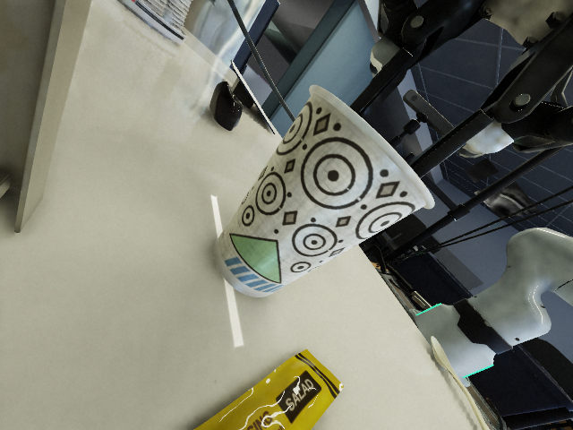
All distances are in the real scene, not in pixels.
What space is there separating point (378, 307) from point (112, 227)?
29.2 centimetres

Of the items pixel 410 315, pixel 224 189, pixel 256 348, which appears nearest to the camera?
pixel 256 348

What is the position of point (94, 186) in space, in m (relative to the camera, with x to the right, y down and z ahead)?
(-0.108, -0.016, 0.108)

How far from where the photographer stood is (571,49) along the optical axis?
0.224ft

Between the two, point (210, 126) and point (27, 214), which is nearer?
point (27, 214)

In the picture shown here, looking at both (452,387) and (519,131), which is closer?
(519,131)

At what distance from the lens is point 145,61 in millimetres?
296

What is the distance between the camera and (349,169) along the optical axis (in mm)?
75

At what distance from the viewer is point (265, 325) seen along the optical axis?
12.2 centimetres

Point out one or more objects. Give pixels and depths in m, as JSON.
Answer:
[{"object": "coffee cup", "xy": [361, 192], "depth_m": 0.077}, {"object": "power cord", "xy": [268, 77], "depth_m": 0.398}, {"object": "cream spoon", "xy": [440, 355], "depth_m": 0.281}]

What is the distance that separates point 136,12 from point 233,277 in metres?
0.679

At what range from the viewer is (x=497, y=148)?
84mm

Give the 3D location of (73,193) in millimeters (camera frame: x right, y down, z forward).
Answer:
(-108, -11, 98)

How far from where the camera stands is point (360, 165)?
73mm

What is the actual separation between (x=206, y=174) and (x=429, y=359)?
1.194 feet

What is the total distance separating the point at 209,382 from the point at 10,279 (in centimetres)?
8.1

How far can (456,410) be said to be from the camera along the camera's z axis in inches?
8.39

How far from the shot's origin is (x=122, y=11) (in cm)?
40.4
